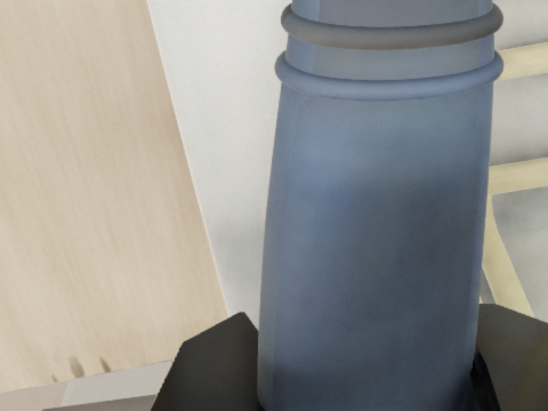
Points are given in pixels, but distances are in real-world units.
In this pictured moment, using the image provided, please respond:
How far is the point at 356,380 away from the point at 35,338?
0.177m

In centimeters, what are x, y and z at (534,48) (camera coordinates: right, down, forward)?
(5.0, -3.0, 15.3)

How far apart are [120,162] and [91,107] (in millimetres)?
16

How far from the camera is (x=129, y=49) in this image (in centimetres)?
19.1

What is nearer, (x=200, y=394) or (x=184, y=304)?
(x=200, y=394)

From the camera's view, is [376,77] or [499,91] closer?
[376,77]

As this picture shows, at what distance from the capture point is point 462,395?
0.269 ft

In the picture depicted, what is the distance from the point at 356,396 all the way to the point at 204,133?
4.8 cm

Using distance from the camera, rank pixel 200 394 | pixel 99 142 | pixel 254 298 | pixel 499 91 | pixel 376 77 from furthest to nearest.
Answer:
pixel 99 142
pixel 499 91
pixel 254 298
pixel 200 394
pixel 376 77

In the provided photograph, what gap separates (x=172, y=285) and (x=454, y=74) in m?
0.170

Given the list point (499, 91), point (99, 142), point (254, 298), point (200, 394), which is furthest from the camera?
point (99, 142)

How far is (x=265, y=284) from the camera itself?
2.88 inches

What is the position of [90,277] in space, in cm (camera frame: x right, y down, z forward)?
(-5.1, 2.0, 22.2)

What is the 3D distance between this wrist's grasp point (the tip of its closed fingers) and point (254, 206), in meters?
0.029

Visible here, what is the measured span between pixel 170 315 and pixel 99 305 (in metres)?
0.020

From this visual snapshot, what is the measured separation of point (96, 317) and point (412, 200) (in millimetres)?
177

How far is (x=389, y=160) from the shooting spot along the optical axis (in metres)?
0.064

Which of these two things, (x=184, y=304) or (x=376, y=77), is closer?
(x=376, y=77)

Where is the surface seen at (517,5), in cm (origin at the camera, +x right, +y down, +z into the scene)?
(4.7, -3.8, 15.4)

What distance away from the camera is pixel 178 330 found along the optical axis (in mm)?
231

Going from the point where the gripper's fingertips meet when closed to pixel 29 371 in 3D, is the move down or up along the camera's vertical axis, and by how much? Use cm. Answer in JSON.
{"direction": "down", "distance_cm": 3.0}

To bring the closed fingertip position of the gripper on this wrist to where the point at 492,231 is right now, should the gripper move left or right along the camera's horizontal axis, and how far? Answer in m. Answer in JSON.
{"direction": "right", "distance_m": 0.036}

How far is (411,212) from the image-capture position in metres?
0.067

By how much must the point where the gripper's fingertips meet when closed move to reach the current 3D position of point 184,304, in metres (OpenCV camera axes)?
(-0.034, 0.008, 0.129)

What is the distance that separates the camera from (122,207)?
211 mm

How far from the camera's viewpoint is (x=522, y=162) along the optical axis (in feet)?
0.546

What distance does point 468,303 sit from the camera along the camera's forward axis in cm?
7.5
